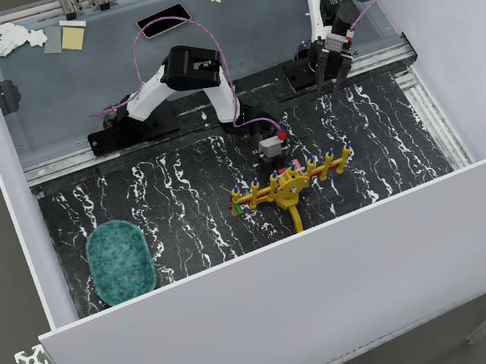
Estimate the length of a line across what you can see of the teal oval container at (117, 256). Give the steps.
Physical size ≈ 15.2 cm
Edge pixels: (90, 270), (149, 251)
Size in pixels = √((149 − 90)² + (270 − 251)²) = 62 px
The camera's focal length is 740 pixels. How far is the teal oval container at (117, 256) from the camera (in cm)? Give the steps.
Distance = focal length × physical size / size in pixels = 740 × 15.2 / 62 = 181.4 cm
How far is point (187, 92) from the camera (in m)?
2.17
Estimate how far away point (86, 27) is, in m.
2.24
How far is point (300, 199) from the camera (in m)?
2.05
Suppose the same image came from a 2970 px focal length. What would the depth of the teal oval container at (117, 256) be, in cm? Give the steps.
Distance = focal length × physical size / size in pixels = 2970 × 15.2 / 62 = 728.1 cm
